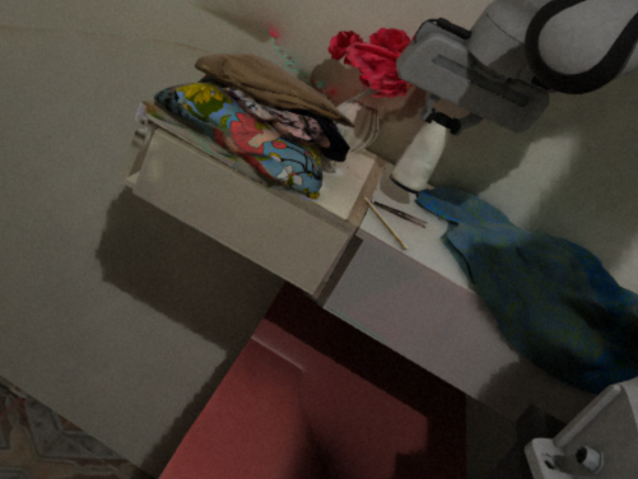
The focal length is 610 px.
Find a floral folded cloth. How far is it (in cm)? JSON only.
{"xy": [231, 124], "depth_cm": 76.7}
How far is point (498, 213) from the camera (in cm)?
97.0
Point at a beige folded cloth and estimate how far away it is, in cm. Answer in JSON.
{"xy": [248, 79], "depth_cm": 81.0}
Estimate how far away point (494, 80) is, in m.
0.77
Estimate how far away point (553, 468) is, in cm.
45.9
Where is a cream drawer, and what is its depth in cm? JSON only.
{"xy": [229, 204], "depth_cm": 78.4}
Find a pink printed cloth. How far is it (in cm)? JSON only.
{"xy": [290, 121], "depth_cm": 78.5}
